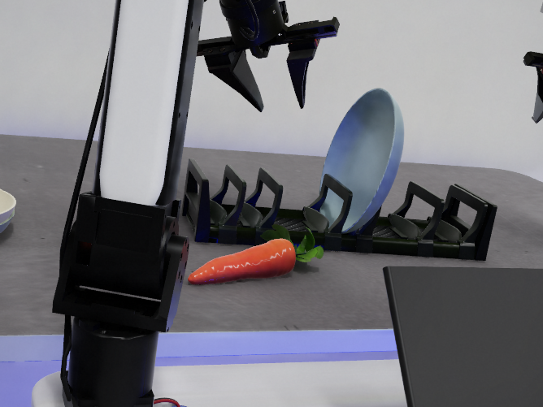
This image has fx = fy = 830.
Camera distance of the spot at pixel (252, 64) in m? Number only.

1.52

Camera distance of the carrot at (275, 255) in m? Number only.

0.92

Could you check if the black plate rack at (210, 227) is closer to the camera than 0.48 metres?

nope

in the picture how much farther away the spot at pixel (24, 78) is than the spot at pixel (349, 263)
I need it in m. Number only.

0.37

